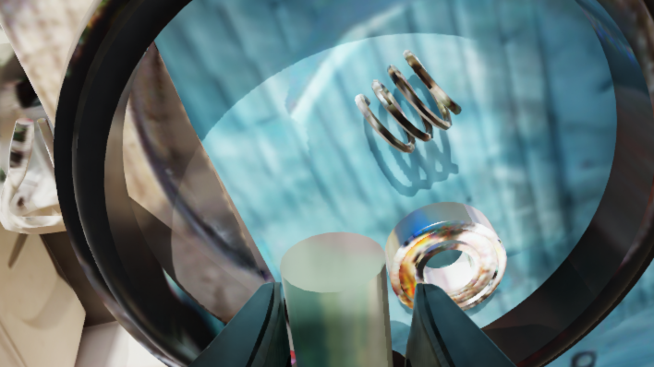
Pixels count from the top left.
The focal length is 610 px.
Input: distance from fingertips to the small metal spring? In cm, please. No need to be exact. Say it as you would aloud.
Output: six centimetres
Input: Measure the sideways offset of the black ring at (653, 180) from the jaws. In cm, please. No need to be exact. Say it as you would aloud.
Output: right eight centimetres
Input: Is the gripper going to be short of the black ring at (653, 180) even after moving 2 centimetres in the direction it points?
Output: yep
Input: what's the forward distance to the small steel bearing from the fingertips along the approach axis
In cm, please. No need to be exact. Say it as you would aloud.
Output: six centimetres
